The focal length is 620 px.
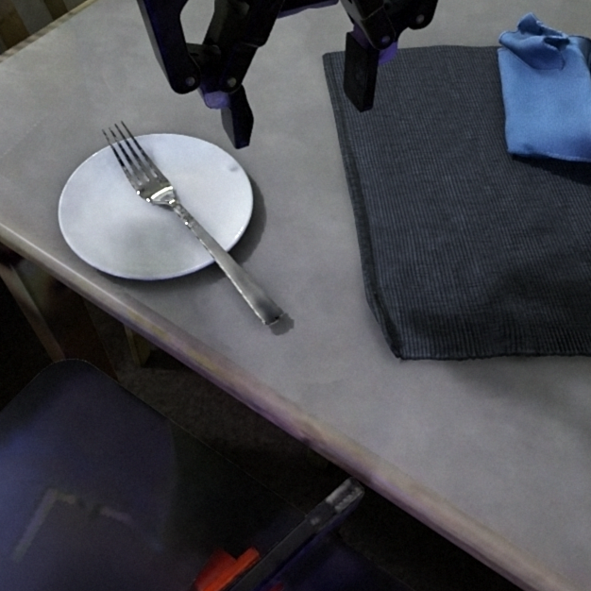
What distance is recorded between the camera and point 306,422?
37.7 cm

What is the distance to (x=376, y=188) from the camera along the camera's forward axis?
1.568 ft

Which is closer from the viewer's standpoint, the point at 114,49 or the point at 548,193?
the point at 548,193

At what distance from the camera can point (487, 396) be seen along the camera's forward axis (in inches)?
15.39

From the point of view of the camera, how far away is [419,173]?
48.9 cm

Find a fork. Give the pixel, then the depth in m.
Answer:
(253, 295), 0.411 m

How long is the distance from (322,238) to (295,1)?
21.5 cm

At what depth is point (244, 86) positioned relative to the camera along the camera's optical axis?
21.33 inches

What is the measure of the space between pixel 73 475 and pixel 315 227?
23.1 centimetres

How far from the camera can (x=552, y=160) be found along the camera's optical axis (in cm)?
50.4

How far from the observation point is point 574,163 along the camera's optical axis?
503 mm

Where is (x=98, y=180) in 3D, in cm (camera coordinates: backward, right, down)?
(-46.2, -14.8, -8.7)

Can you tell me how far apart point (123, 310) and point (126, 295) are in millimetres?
10

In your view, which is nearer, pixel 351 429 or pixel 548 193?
pixel 351 429

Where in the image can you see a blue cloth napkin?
[560,74]

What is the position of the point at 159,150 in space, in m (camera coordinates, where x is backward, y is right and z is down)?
(-0.481, -0.107, -0.114)

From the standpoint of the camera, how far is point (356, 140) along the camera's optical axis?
0.506 m

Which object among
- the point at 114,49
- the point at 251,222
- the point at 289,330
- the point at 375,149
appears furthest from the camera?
the point at 114,49

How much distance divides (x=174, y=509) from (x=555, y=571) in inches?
8.38
